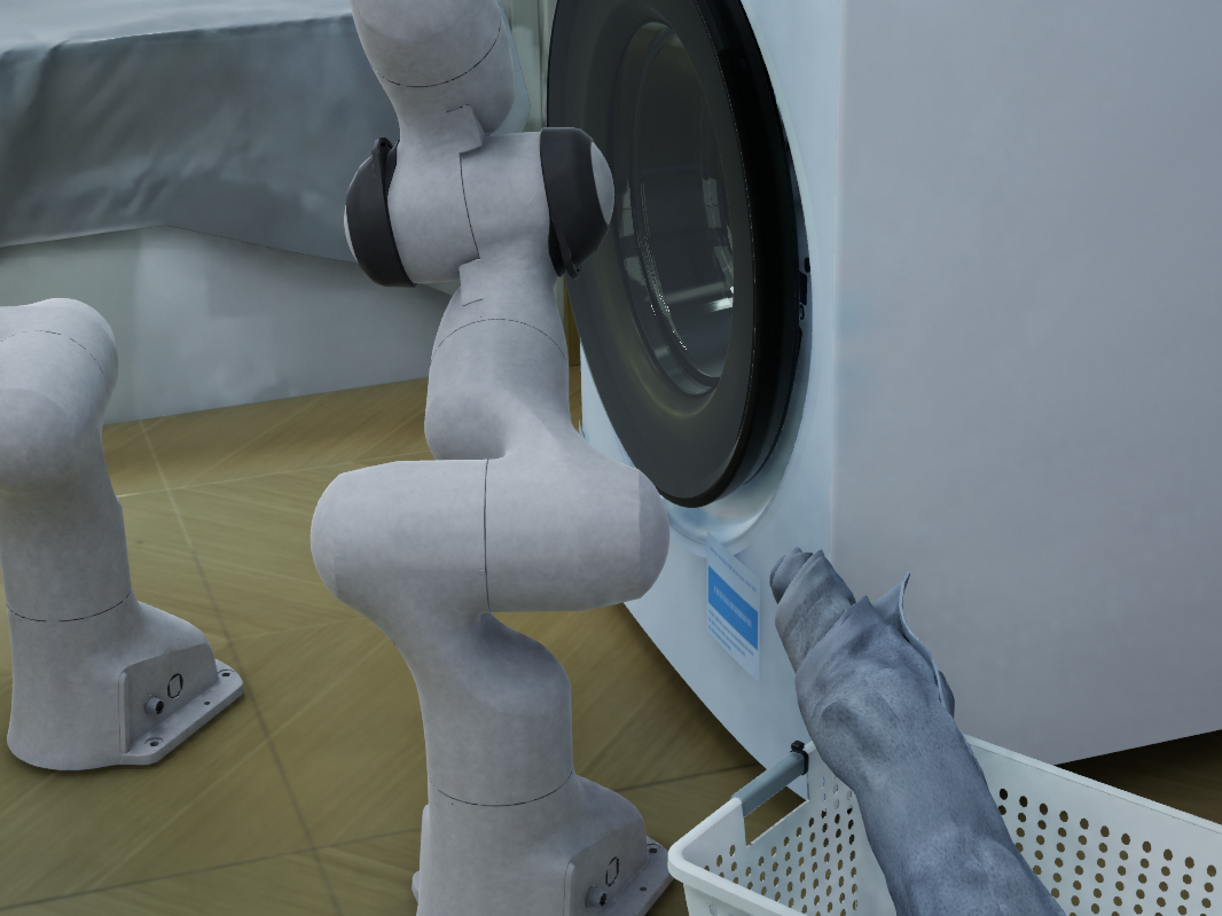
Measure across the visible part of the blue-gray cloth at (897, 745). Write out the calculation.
Real span ≈ 8.6 cm
Edge pixels: (835, 775), (954, 720)
Span in pixels = √((954 − 835)² + (775 − 720)²) = 131 px
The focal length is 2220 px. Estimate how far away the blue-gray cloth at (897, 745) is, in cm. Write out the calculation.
Depth = focal length × real span ÷ span in pixels = 2220 × 8.6 ÷ 131 = 145.7 cm
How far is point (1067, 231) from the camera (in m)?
1.664
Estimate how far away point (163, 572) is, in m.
2.333
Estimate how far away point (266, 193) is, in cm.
264.6
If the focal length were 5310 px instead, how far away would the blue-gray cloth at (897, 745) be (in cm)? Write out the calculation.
Depth = focal length × real span ÷ span in pixels = 5310 × 8.6 ÷ 131 = 348.6 cm
